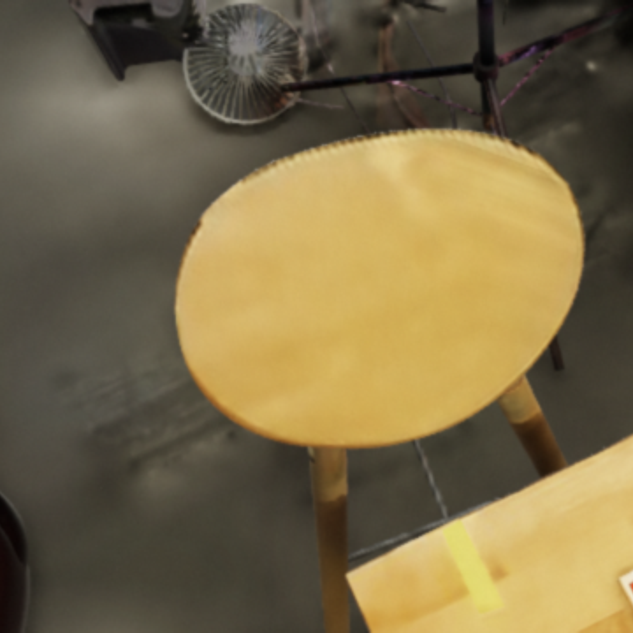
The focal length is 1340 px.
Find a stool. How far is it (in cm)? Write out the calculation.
Location: (436, 312)
Edge pixels: (248, 429), (583, 253)
Size in the image = √((583 - 248)² + (429 - 253)²) = 378 px
Physical size ≈ 37.2 cm
Distance = focal length × physical size / size in the image = 1340 × 37.2 / 378 = 131.9 cm
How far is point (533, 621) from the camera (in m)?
1.28
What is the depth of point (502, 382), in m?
1.32
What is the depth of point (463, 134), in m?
1.41
